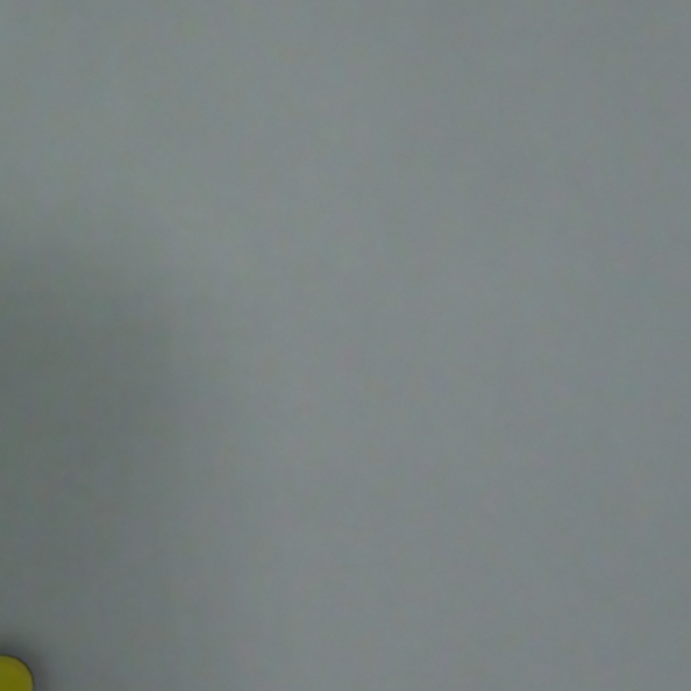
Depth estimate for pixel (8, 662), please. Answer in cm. 15.3 cm
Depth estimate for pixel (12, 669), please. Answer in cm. 15.3 cm
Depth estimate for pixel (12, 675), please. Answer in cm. 15.2 cm
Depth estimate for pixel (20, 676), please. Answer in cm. 15.3 cm
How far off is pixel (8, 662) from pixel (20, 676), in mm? 2 mm
